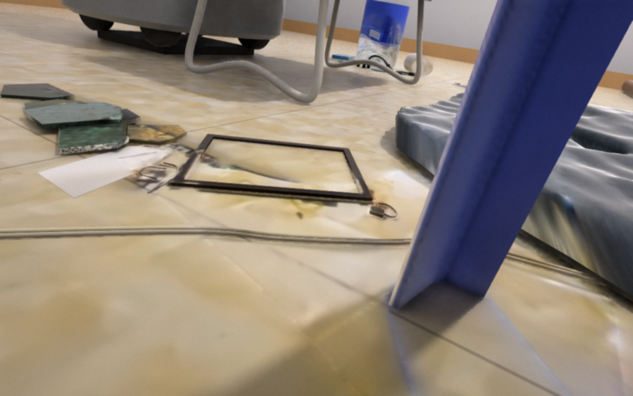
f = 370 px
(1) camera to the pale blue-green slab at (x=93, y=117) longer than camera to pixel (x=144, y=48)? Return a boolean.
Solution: False
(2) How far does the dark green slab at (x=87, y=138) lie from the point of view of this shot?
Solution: Approx. 13.8 in
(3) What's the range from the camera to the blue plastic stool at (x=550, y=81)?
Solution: Approx. 6.6 in
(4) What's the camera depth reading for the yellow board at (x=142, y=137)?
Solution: Approx. 15.0 in
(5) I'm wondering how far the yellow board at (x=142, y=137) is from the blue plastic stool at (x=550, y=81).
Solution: Approx. 13.9 in
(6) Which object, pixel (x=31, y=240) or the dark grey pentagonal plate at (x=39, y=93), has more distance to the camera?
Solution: The dark grey pentagonal plate at (x=39, y=93)
